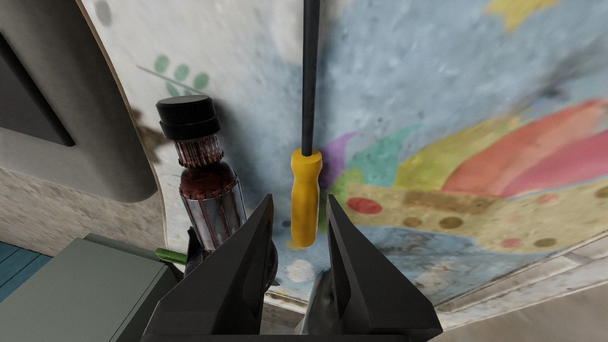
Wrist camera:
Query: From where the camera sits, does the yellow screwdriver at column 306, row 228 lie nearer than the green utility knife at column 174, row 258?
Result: yes
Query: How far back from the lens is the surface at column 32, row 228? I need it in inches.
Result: about 44.2 in
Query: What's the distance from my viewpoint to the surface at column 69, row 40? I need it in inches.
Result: about 7.3 in
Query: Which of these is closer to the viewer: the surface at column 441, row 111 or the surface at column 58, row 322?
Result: the surface at column 441, row 111
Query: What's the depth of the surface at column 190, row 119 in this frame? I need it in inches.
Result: about 3.9 in
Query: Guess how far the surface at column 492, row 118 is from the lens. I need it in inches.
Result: about 3.7 in
